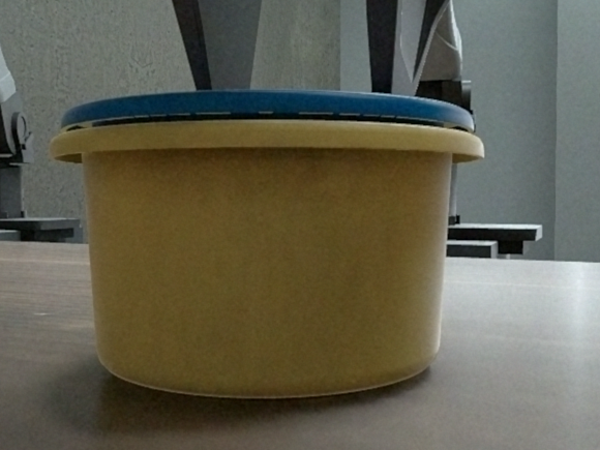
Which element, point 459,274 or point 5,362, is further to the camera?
point 459,274

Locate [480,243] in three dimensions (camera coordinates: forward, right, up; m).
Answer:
(0.537, 0.140, -0.014)

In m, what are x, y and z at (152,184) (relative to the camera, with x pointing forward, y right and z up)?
(0.112, -0.024, 0.007)

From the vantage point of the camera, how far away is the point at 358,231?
0.112 metres

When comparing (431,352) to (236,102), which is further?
(431,352)

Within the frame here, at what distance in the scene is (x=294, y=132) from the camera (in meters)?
0.101

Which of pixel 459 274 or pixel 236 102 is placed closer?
pixel 236 102

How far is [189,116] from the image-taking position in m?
0.110

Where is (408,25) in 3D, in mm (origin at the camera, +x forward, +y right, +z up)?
(132, 21, 38)

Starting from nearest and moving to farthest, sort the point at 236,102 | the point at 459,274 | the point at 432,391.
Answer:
the point at 236,102
the point at 432,391
the point at 459,274

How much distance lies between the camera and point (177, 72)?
2009 millimetres

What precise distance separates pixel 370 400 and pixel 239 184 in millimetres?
44

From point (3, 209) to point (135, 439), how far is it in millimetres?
749

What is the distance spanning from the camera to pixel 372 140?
10.5 cm

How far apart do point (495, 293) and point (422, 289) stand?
136mm

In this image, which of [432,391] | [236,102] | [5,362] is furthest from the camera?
[5,362]

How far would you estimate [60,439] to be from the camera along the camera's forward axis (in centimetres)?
10.0

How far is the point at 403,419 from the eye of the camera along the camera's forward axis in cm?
10.9

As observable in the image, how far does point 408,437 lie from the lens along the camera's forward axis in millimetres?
101

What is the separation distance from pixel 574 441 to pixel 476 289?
0.537 feet

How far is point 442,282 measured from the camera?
13.4 centimetres

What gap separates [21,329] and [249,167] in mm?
106

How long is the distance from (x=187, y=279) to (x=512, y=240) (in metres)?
0.477
